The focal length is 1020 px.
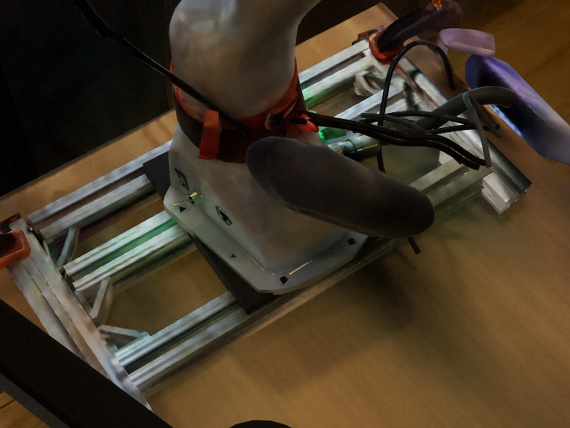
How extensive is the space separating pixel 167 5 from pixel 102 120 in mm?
297

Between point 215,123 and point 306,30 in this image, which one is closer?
point 215,123

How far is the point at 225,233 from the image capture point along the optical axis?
1017mm

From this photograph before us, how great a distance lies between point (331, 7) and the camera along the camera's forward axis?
1817 millimetres

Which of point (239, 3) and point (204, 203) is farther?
point (204, 203)

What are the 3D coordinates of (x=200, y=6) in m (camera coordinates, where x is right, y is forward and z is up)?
(-0.073, 0.874, 0.177)

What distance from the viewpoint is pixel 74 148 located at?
1.64m

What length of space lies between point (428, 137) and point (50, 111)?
75.7 centimetres

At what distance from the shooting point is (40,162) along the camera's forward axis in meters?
1.61

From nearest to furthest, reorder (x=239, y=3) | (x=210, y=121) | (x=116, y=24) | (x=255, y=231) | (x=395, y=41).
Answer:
(x=239, y=3), (x=210, y=121), (x=255, y=231), (x=395, y=41), (x=116, y=24)

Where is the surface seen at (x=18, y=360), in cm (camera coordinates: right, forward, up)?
(-8.5, 32.5, -4.7)

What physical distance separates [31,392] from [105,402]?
0.078 ft

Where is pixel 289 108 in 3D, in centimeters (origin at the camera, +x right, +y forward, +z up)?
(0.4, 91.9, 9.4)

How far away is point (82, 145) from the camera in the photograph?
65.02 inches

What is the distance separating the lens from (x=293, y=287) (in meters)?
0.99

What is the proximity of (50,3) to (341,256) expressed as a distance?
2.079ft

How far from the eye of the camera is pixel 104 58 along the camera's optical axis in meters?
1.54

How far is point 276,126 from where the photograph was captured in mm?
911

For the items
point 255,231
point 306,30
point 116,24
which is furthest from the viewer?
point 306,30

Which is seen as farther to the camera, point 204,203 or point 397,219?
point 204,203

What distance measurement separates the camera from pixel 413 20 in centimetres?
116.3

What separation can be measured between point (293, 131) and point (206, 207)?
130mm

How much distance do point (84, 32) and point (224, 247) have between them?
59.5cm
